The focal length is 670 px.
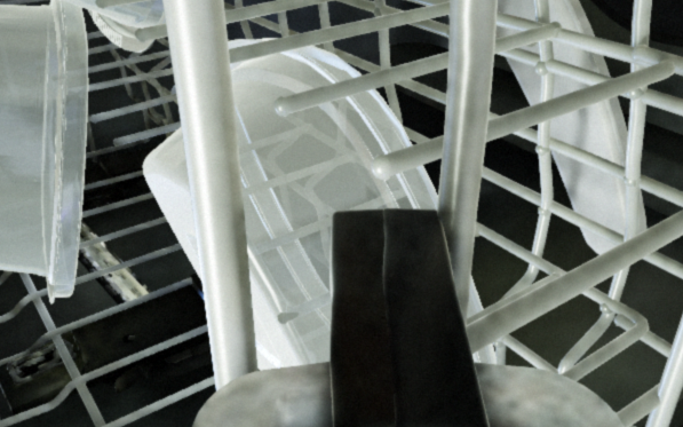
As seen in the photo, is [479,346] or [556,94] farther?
[556,94]

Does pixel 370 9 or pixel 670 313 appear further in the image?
pixel 670 313

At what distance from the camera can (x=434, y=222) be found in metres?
0.078

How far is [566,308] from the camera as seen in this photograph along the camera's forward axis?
455 mm

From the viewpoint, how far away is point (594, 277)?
0.107 m

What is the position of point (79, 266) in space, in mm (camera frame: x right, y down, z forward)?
(-193, 39, 496)

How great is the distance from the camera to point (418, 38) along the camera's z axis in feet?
2.732

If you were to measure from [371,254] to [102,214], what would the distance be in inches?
20.88

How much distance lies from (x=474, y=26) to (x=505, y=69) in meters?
0.710

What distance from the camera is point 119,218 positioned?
55.8 centimetres

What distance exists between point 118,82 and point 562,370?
31.5cm

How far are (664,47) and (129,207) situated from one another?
1.565ft

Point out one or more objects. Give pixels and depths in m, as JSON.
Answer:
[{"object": "clear container", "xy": [13, 166], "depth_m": 0.334}]

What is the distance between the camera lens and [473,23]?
6.6cm

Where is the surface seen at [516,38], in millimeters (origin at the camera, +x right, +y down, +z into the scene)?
(45, -45, 174)

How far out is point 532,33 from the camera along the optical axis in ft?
0.579

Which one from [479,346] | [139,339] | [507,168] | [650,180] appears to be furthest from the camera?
[507,168]

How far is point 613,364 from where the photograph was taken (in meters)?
0.407
